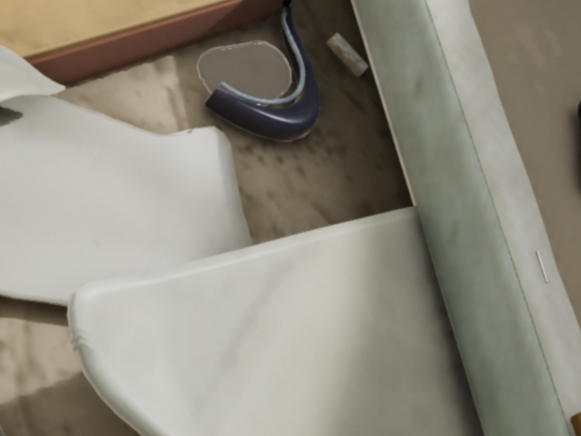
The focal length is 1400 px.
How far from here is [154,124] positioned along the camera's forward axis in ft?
1.41

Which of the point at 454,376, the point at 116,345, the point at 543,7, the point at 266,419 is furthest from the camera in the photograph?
the point at 543,7

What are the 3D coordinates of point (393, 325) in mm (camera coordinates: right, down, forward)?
(29, 30, 393)

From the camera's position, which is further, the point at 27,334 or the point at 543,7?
the point at 543,7

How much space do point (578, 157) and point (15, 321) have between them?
7.25 inches

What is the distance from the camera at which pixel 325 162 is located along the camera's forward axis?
469 millimetres

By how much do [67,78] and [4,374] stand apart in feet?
0.32

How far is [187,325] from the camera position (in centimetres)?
33.1

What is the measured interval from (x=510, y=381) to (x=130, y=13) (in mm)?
153

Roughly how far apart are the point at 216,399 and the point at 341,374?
0.05 metres

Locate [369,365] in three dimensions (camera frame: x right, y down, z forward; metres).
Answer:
(0.022, 0.040, 0.380)

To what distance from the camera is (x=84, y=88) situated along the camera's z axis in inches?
16.51

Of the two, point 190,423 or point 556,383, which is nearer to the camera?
point 190,423

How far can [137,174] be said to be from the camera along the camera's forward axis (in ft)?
1.33

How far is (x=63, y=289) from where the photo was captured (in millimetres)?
370

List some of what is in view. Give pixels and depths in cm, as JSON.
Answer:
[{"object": "broken glasses", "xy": [243, 89], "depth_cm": 45.6}]

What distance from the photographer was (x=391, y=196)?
480 mm

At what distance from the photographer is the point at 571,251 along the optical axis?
411 mm
